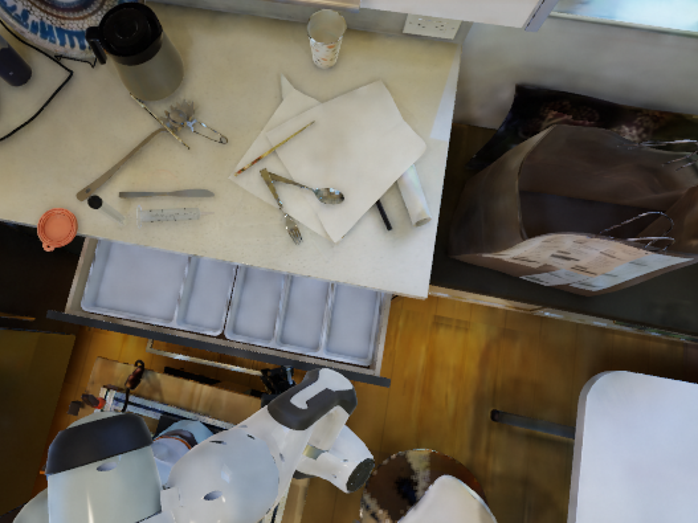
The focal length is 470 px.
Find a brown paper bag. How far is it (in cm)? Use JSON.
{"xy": [575, 212], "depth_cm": 145.4}
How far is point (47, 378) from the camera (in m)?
1.679
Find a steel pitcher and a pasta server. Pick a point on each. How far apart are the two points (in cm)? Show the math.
Steel pitcher: at (163, 78), depth ~ 109.0 cm
Pasta server: at (98, 184), depth ~ 111.6 cm
Offset across the image ~ 28.9 cm
Depth offset = 111.6 - 109.0 = 2.6 cm
Straight-line distance = sqrt(offset across the image**2 + depth offset**2) = sqrt(28.9**2 + 2.6**2) = 29.0 cm
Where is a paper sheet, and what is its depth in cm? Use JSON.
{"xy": [382, 143], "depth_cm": 104.7}
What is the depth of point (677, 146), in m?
1.241
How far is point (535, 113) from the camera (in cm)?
127.0
